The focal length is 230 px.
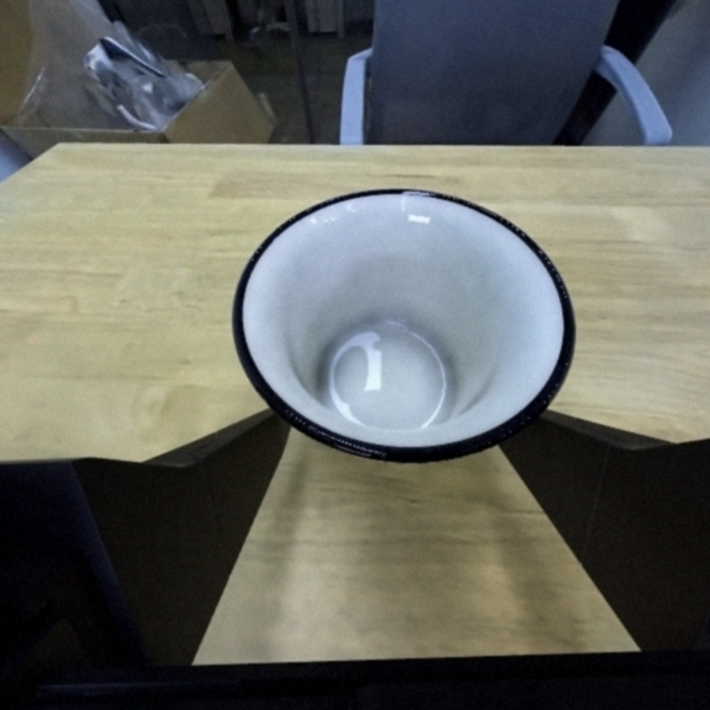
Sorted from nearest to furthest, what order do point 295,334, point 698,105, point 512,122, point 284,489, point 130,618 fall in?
point 130,618
point 295,334
point 284,489
point 512,122
point 698,105

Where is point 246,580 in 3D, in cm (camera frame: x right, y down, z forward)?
(-4.7, 9.9, 10.8)

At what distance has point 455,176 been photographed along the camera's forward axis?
24.2 centimetres

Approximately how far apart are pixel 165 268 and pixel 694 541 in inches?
11.57

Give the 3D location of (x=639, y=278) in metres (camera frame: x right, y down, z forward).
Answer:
(0.220, -0.060, 0.167)

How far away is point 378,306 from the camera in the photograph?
14.0cm

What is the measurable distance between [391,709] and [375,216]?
11.2 cm

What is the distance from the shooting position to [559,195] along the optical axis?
8.56 inches

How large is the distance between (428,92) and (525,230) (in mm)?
606

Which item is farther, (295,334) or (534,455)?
(295,334)

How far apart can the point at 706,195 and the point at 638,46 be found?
3.911ft

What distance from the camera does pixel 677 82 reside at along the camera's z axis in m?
0.896

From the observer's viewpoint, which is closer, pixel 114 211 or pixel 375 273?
pixel 375 273

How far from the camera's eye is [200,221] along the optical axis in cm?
23.0

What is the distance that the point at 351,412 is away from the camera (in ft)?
0.417

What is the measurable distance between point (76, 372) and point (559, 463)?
0.853 feet

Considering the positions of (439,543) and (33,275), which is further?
(33,275)

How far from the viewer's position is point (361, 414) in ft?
0.413

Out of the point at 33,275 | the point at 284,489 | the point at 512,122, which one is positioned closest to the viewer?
the point at 284,489

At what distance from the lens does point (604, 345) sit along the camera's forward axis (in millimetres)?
145

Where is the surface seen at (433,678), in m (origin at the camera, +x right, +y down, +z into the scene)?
(0.010, 0.041, 0.030)

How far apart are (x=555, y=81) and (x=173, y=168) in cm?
79.9

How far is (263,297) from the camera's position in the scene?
0.075 metres
